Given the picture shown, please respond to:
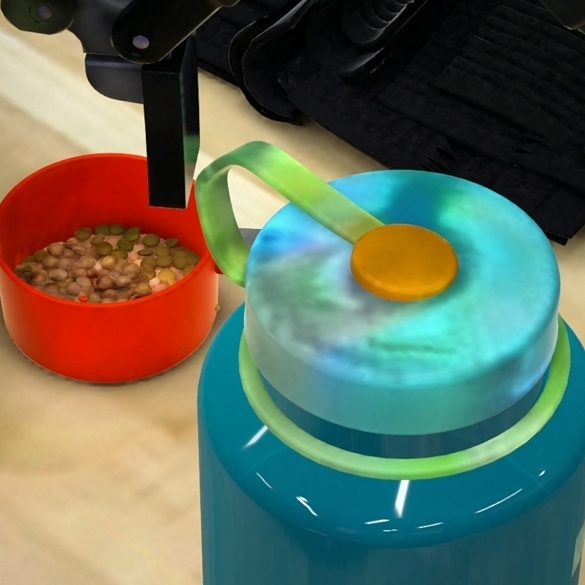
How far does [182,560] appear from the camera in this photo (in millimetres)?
757

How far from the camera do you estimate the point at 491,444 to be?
538 mm

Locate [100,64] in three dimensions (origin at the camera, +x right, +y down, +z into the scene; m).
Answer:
(-0.038, -0.045, 0.494)

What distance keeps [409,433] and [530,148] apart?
34.5cm

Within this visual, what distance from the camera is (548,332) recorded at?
536mm

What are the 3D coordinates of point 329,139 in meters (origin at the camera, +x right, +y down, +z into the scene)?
(0.013, -0.054, 0.896)

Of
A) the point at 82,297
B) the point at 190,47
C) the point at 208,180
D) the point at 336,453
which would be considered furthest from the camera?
the point at 82,297

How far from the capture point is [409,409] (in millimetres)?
525

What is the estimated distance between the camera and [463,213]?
555mm

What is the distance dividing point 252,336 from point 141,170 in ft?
0.987

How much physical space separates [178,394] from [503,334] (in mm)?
291

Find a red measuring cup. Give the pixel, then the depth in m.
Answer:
[90,355], 0.799 m

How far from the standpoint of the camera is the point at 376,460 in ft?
1.756

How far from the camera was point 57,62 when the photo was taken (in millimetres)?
928

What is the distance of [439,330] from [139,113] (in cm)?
39.5

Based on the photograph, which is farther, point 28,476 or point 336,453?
point 28,476

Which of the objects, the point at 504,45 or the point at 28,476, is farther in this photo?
the point at 504,45

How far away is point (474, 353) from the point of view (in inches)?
20.64
